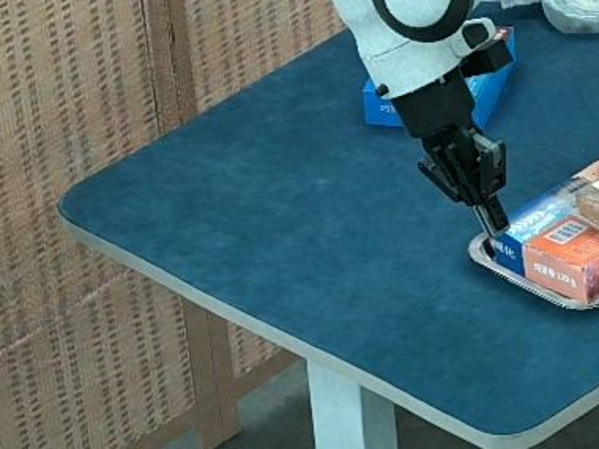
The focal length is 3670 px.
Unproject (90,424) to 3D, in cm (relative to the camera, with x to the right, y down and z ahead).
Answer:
(-26.2, 25.1, 462.1)

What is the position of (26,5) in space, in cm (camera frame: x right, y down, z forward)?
(-31.9, -25.6, 429.0)

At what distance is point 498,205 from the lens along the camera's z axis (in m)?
3.638

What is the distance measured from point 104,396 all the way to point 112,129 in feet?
1.205

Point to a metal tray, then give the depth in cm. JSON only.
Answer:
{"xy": [483, 252], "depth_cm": 377.5}

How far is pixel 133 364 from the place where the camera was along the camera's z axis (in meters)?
4.636

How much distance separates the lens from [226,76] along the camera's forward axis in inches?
179.98

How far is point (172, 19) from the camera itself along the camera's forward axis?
4.456m

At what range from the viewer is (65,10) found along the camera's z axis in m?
4.336

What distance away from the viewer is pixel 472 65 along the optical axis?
11.937 ft

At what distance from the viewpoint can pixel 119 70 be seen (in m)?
4.432

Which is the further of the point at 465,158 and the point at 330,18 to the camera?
the point at 330,18

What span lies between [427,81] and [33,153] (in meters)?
0.923

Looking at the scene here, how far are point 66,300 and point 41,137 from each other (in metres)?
0.235

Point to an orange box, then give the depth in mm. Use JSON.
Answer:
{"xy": [568, 243], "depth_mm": 3697}

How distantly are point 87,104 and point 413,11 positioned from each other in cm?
103.2

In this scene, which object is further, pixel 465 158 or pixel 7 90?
pixel 7 90

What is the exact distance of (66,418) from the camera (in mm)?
4587

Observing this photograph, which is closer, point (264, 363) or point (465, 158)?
point (465, 158)
